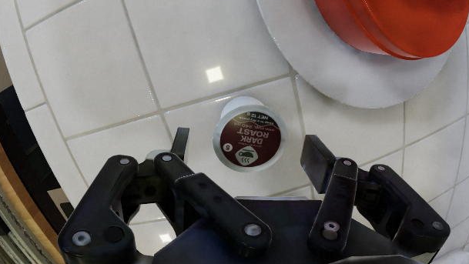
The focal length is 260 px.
approach-axis distance from fingertips to the spot at pixel (152, 56): 4.7 cm.
range to the spot at pixel (419, 151) from gripper tips: 21.9 cm.
horizontal and vertical end effector correction for the spot at pixel (152, 56): Left by 6.9 cm; up by 4.9 cm.
